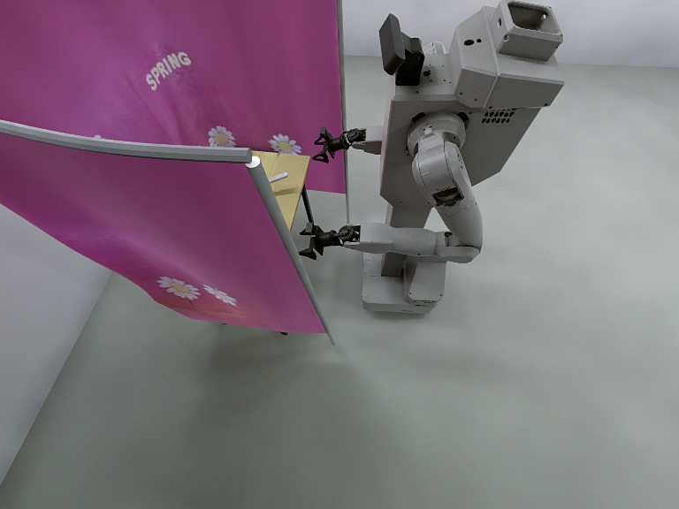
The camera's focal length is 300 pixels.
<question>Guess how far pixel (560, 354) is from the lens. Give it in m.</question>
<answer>Its depth is about 1.96 m.</answer>
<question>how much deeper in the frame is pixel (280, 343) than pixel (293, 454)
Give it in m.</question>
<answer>Depth difference is 0.28 m.</answer>
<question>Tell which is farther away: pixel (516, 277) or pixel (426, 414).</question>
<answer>Pixel (516, 277) is further away.</answer>
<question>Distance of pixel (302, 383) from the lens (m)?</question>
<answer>Somewhere near 1.96 m.</answer>
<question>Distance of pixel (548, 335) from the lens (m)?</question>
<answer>That's 2.02 m.</answer>
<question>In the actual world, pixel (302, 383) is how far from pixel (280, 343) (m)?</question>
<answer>Close to 0.31 m.</answer>
